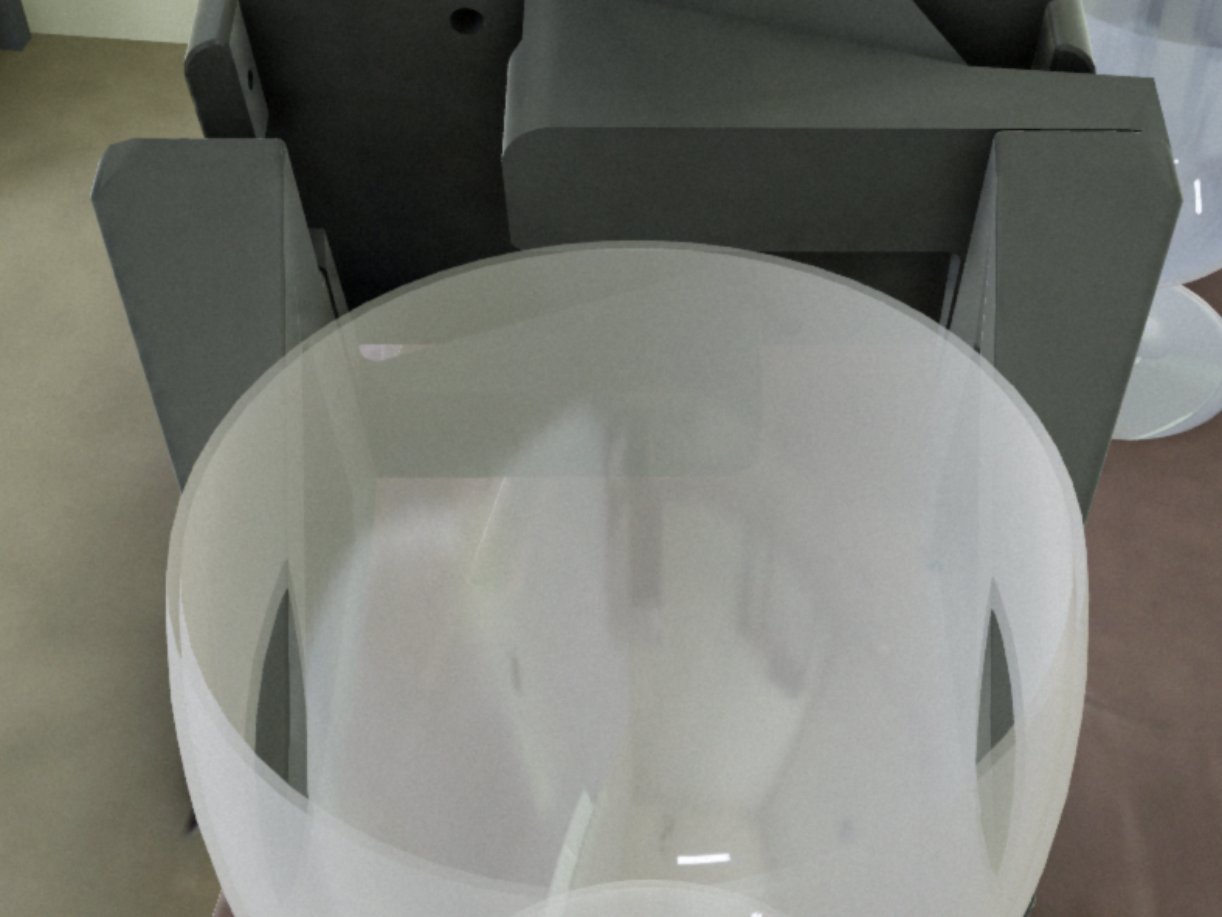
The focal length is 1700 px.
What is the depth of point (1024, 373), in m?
0.17
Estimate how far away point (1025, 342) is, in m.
0.17
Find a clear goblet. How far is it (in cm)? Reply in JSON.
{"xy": [771, 622], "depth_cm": 19.0}
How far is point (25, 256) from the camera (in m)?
1.65
